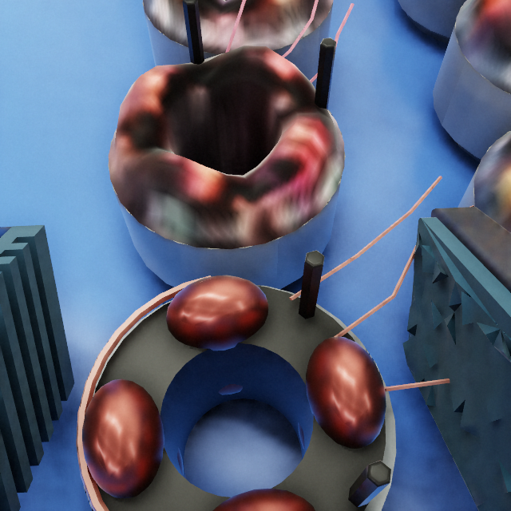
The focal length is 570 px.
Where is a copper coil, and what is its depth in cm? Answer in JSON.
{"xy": [253, 148], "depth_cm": 9.5}
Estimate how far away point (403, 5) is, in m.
0.126
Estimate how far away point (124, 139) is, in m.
0.080
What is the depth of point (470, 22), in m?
0.096
